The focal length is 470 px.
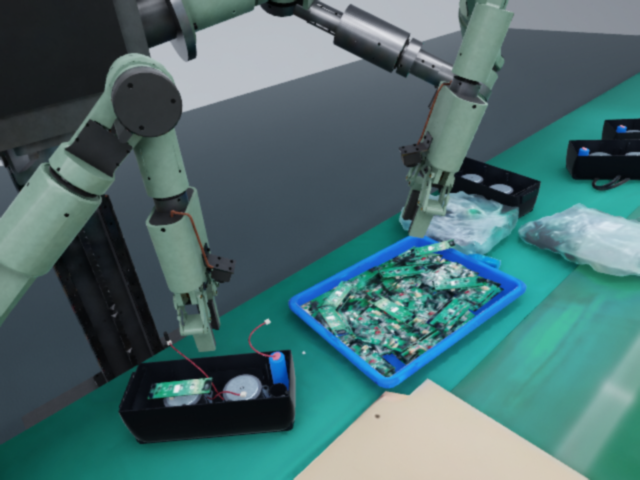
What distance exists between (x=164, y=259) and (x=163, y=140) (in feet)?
0.430

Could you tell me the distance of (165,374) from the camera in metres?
0.690

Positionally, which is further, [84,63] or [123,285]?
[123,285]

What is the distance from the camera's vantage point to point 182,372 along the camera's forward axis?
68.9 centimetres

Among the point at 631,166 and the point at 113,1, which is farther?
the point at 631,166

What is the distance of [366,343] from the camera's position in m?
0.748

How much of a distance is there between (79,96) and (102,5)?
0.406 feet

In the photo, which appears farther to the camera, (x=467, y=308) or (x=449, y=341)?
(x=467, y=308)

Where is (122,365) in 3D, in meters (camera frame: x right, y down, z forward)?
(-0.496, 0.315, 1.189)

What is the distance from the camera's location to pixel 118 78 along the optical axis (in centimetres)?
39.7

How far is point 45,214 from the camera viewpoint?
0.433 meters

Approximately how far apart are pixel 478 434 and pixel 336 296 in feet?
1.069

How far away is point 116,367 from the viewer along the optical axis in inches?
46.43

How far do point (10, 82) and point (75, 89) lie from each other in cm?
7.6

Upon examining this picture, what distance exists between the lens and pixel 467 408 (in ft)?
2.059

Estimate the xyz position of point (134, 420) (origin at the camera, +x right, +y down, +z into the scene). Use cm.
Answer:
(-23.7, 23.1, 60.7)

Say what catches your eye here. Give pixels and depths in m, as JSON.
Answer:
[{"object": "black speaker housing", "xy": [259, 404], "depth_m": 0.602}, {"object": "plastic bag", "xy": [593, 227], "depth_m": 0.904}, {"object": "blue tray", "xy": [495, 306], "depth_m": 0.767}]

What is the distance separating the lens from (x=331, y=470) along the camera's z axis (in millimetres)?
567
